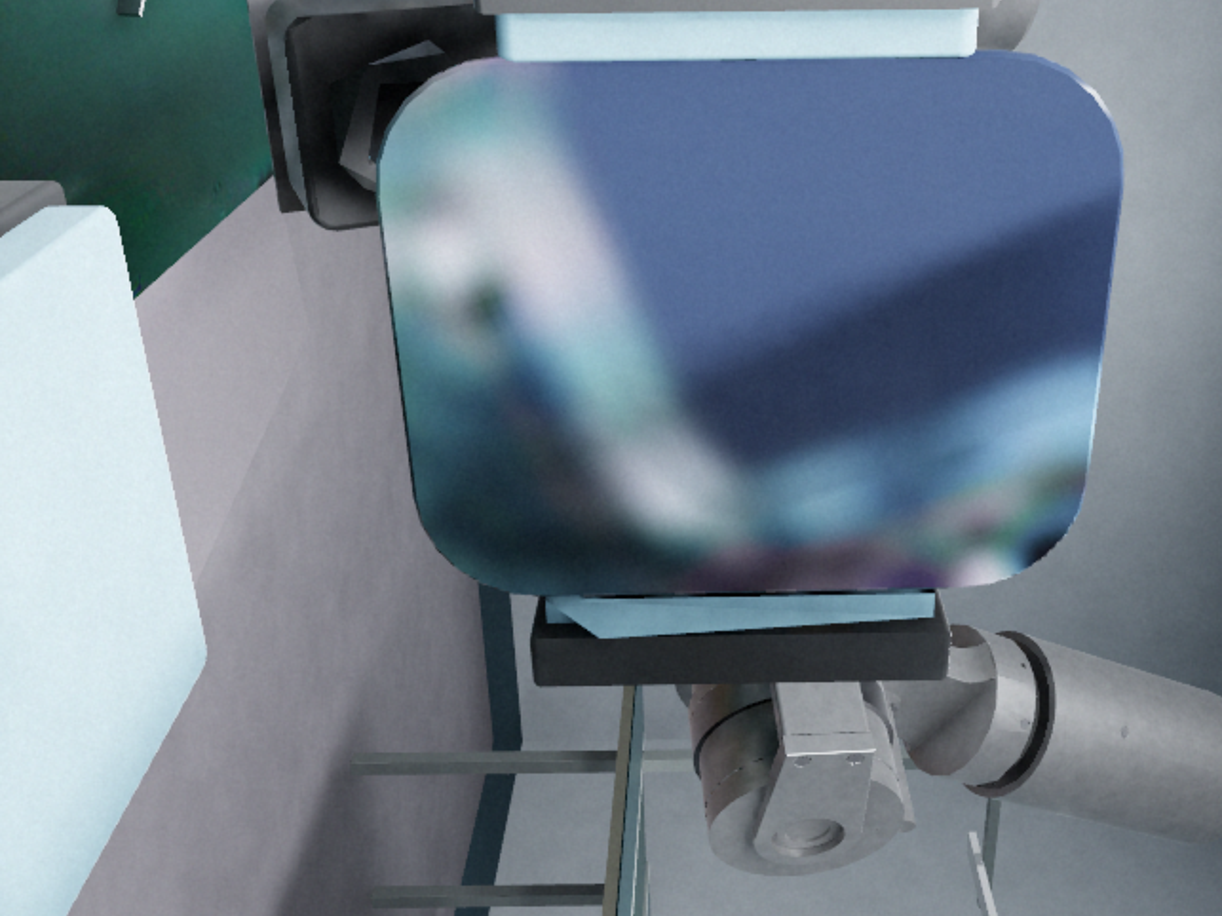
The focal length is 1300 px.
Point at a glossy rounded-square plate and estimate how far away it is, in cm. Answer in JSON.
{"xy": [552, 261], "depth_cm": 8.2}
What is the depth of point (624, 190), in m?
0.080
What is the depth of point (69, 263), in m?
0.061
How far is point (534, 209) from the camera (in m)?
0.081
